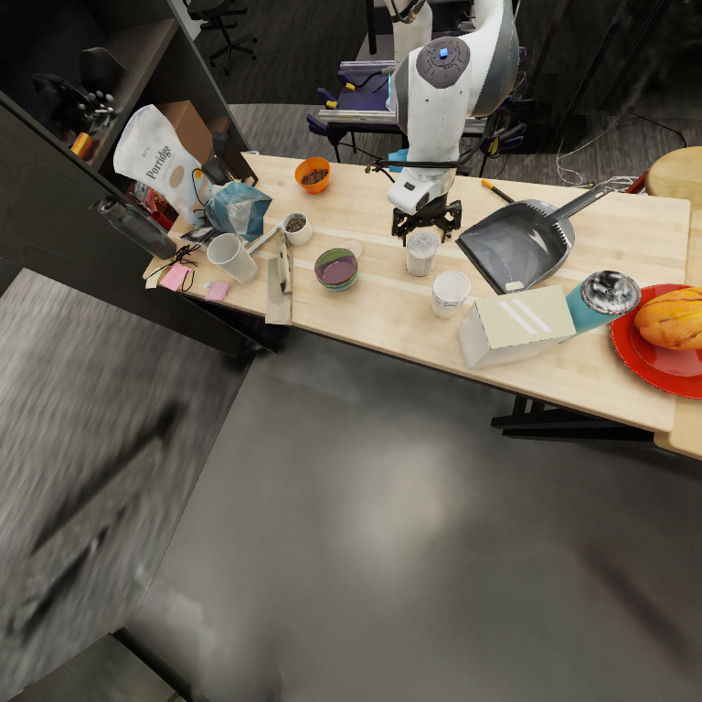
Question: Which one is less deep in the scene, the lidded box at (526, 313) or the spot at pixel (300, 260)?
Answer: lidded box at (526, 313)

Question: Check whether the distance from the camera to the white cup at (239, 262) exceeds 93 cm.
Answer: No

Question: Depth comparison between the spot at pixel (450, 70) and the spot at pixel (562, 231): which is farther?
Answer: spot at pixel (562, 231)

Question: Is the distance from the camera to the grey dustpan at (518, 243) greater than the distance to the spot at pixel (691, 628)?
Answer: No

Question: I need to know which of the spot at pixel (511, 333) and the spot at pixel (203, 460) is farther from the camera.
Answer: spot at pixel (203, 460)

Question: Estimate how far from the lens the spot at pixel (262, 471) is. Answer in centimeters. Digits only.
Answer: 161.0

